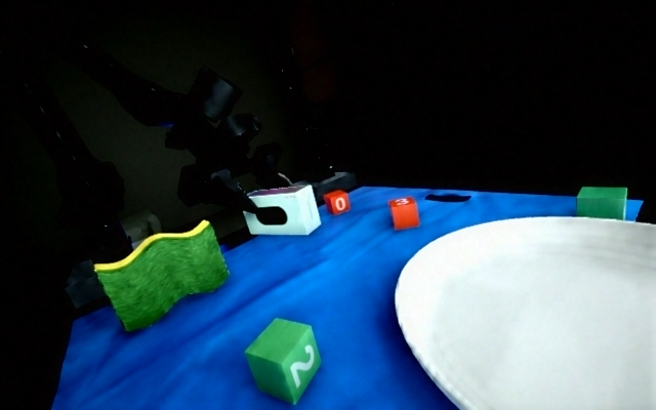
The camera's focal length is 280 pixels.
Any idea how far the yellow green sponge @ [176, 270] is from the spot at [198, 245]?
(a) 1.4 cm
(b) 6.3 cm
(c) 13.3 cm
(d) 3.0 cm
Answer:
(d)
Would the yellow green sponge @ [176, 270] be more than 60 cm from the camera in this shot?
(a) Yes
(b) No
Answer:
(b)
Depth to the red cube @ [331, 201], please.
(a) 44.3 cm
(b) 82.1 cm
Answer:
(a)
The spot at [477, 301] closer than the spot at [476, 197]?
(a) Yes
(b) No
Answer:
(a)
